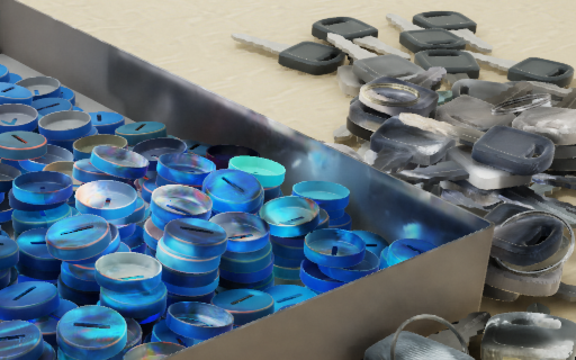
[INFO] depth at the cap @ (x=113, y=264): 15.6 inches
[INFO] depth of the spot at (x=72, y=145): 19.1 inches
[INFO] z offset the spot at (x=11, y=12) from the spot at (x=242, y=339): 8.9 inches
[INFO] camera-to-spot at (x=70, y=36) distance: 21.8 inches
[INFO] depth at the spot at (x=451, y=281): 16.1 inches
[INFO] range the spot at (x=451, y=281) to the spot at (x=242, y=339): 3.2 inches
